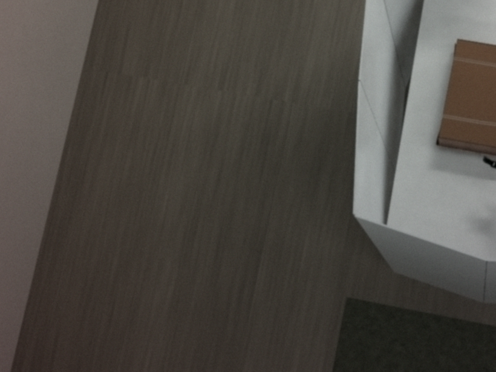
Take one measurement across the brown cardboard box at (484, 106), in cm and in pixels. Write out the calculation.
Actual span: about 40.6 cm
Opposite edges: (476, 153), (495, 44)
Apparent span = sqrt((495 - 476)^2 + (153 - 44)^2) = 111 px
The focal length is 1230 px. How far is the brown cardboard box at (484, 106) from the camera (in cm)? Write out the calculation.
Distance from the camera = focal length * actual span / apparent span = 1230 * 40.6 / 111 = 449.9 cm
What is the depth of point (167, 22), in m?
5.638
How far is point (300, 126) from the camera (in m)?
5.452
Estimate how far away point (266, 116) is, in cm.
548.4
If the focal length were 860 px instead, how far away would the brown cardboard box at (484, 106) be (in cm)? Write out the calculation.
Distance from the camera = focal length * actual span / apparent span = 860 * 40.6 / 111 = 314.6 cm
